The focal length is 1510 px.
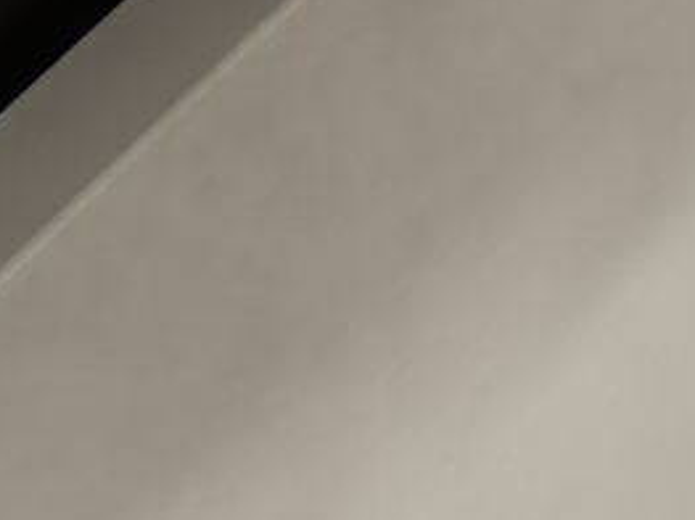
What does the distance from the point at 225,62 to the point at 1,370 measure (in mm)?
49

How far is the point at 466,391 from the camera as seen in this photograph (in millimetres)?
251

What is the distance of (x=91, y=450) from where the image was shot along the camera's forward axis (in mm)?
204

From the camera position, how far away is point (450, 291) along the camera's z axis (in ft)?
0.786

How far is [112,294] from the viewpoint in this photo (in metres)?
0.197

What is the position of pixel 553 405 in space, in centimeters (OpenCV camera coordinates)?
(3.7, 2.6, 26.8)

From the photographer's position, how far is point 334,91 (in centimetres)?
20.9

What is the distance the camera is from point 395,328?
0.769 ft

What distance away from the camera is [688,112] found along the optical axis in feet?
0.860

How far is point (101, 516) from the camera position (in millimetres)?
209

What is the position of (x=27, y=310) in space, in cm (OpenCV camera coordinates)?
(-4.0, 0.6, 18.9)

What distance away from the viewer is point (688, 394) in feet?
0.970

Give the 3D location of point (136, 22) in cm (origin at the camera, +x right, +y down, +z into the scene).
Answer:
(-2.9, -3.3, 21.1)
